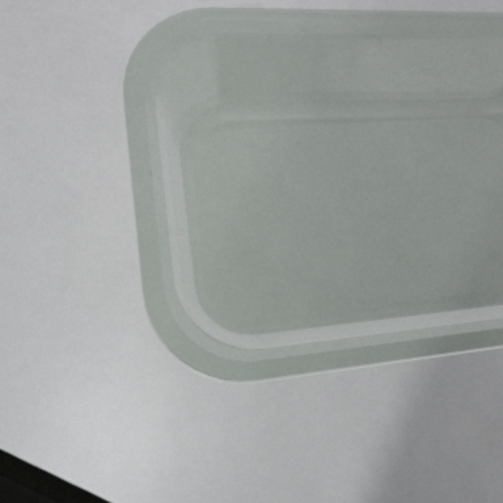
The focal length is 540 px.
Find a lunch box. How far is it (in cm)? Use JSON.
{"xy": [415, 186], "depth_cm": 18.7}
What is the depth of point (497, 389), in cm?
18.9
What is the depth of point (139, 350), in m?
0.165
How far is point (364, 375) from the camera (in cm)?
17.9
